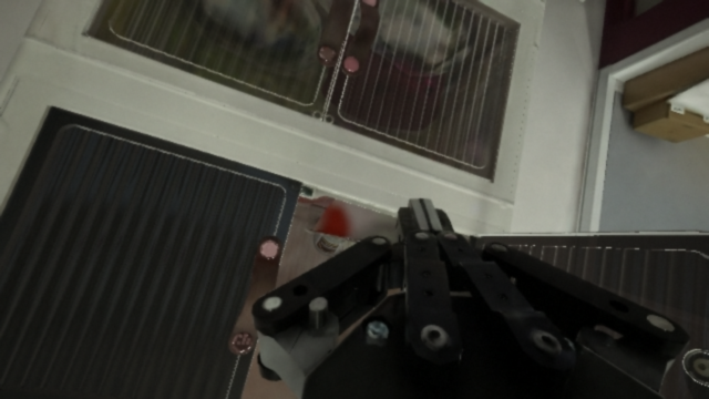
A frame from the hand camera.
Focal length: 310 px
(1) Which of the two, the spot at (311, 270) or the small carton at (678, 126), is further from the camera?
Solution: The small carton at (678, 126).
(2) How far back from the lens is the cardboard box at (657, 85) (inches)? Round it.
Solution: Approx. 29 in.
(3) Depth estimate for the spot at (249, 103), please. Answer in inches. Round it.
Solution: Approx. 11 in.
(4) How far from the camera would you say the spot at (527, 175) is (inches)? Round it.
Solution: Approx. 30 in.
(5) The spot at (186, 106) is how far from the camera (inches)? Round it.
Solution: Approx. 10 in.
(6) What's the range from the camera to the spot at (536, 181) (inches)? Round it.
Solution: Approx. 30 in.
